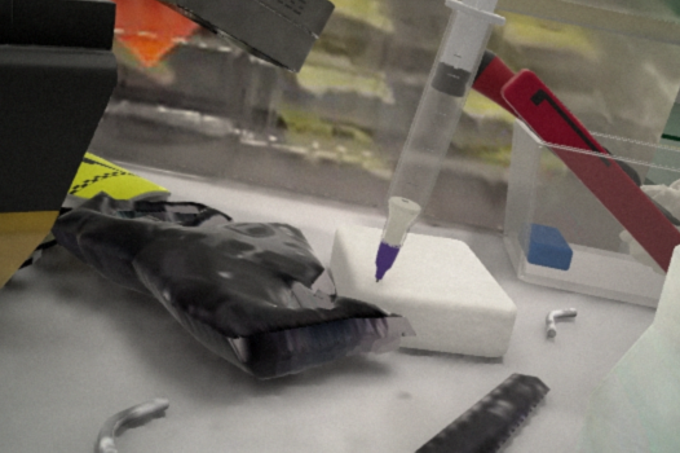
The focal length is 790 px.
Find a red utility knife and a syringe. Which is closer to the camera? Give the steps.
Red utility knife: at (538, 106), depth ≈ 29.0 cm
Syringe: at (400, 203), depth ≈ 20.9 cm
Depths: 20.9 < 29.0
Closer: syringe
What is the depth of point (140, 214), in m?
0.245
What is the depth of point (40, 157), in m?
0.165
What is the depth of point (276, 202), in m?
0.351
